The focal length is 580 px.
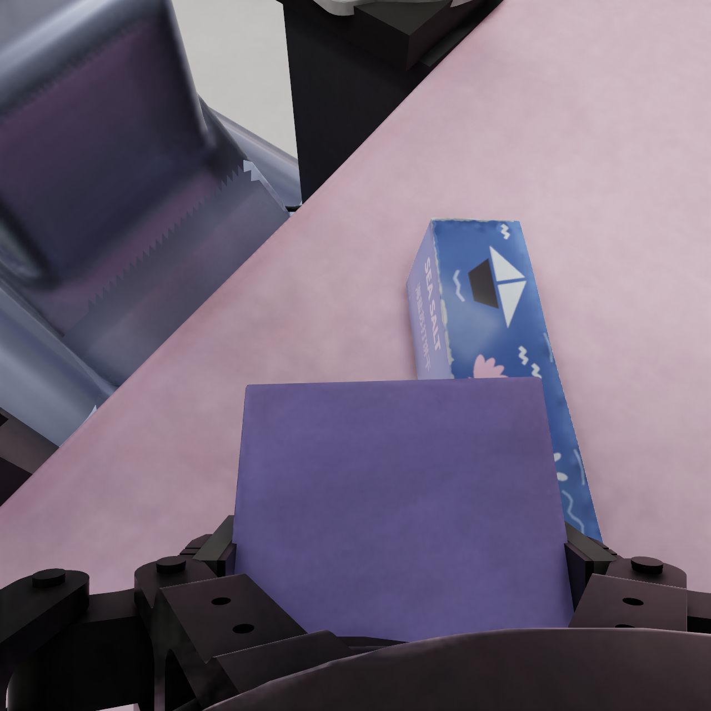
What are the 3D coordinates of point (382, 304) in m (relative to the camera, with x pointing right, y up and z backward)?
(0.015, 0.028, -0.320)

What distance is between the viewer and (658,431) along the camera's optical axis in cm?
29.1

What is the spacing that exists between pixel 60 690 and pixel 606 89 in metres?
0.444

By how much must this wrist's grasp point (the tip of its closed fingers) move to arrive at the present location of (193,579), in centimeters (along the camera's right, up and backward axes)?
(-3.6, 1.3, 4.9)

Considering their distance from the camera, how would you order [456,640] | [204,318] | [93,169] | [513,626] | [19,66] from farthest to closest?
1. [93,169]
2. [19,66]
3. [204,318]
4. [513,626]
5. [456,640]

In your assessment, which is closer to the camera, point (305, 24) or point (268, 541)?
point (268, 541)

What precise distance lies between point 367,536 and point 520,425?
0.042 m

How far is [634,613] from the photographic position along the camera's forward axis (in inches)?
2.82

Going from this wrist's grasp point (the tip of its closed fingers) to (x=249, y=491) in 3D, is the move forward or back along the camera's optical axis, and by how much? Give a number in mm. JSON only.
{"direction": "back", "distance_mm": 22}

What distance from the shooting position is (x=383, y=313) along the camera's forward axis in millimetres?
318

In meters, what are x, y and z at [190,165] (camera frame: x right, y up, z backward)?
(-0.150, 0.172, -0.529)

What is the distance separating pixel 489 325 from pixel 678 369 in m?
0.124

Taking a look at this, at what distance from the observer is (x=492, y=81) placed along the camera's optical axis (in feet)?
1.313

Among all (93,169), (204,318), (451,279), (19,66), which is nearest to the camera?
(451,279)

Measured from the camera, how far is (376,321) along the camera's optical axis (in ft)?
1.036

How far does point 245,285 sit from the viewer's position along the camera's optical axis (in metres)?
0.325

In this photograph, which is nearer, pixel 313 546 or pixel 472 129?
pixel 313 546

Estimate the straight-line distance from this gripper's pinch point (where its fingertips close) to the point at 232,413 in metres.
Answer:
0.163

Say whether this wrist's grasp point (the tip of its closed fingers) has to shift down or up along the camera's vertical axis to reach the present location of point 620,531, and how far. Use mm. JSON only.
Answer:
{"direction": "down", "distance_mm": 31}

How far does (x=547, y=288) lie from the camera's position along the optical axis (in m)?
0.327

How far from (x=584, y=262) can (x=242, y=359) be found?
0.201m

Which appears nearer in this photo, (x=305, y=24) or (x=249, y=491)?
(x=249, y=491)

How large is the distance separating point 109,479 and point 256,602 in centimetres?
22.8

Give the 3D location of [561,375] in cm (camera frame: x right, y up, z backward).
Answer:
(10.7, -1.0, -30.3)

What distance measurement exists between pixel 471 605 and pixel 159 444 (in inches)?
8.12

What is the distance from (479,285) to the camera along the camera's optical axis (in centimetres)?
26.4

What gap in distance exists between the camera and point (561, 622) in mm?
113
